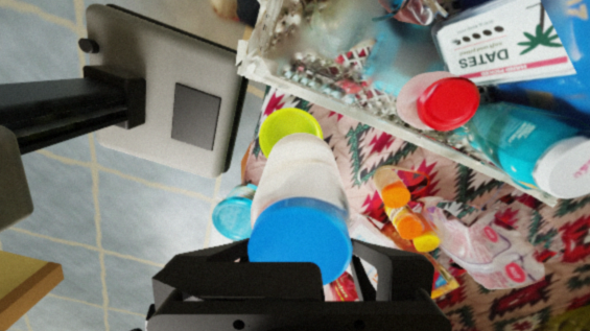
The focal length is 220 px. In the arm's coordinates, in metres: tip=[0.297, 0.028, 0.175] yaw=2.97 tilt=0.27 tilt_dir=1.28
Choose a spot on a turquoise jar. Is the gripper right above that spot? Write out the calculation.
Turquoise jar: pixel (519, 147)
Spot straight below the gripper: (303, 164)
Gap right in the picture ≈ 0.298 m
Gap up in the picture ≈ 0.026 m
Picture right, in the arm's axes = (cos(yaw), sin(yaw)) = (cos(2.97), sin(2.97)) = (-0.985, 0.171)
Picture up, in the arm's axes = (-sin(yaw), cos(yaw)) = (-0.171, -0.985)
Move = gap right · picture right + gap up · picture up = 0.298 · (-0.985, 0.171) + 0.026 · (-0.171, -0.985) = (-0.298, 0.025) m
New position = tip + move = (0.297, 0.028) + (-0.298, 0.025) = (-0.001, 0.053) m
Distance to move = √((-0.298)² + 0.025²) = 0.299 m
Lined up (within 0.02 m)? 0.299 ≥ 0.02, so no
